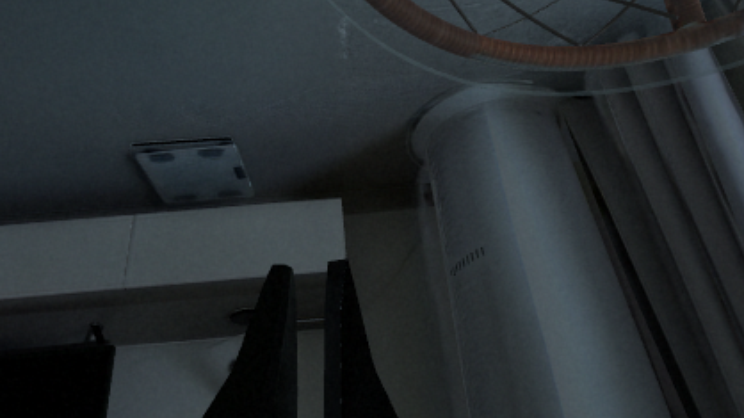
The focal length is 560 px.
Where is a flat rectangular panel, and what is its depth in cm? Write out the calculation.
Position in the image: (178, 175)
Opposite edges: (144, 172), (243, 165)
Size in pixels = √((243 - 144)² + (172 - 165)²) = 99 px
Physical size ≈ 25.3 cm
Depth = focal length · physical size / size in pixels = 560 · 25.3 / 99 = 143.1 cm
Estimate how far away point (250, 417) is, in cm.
9.7
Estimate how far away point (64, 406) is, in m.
1.157
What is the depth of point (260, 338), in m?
0.109
